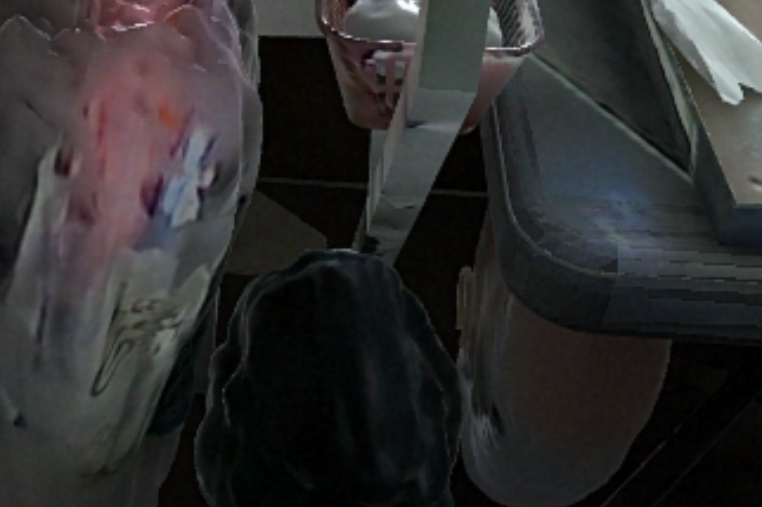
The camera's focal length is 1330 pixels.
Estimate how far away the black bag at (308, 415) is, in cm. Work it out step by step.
True size ≈ 18.4 cm
Opposite edges: (205, 405), (461, 431)
Size in the image = √((461 - 205)² + (431 - 405)²) = 257 px
Depth = focal length · true size / size in the image = 1330 · 18.4 / 257 = 95.2 cm
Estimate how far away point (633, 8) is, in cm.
94.9
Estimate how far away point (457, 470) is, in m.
1.105
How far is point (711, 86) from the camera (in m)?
0.877
